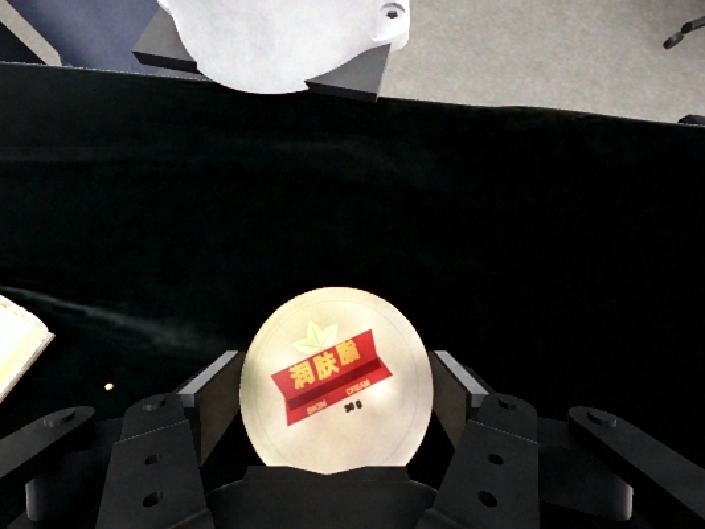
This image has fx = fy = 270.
Tell me if the spot at column 40, row 158 is nearer to the camera than 9 centimeters. True or false? False
Which lies at a shorter distance from the camera: the spot at column 189, row 74 or the spot at column 117, row 35? The spot at column 189, row 74
What distance is the spot at column 627, row 278 from the camera at? 13.9 centimeters
Could you estimate how far the spot at column 291, row 390 is from the camera? 10.6 centimeters
Find the distance between the spot at column 339, row 180 and the camera. 15.5 centimeters
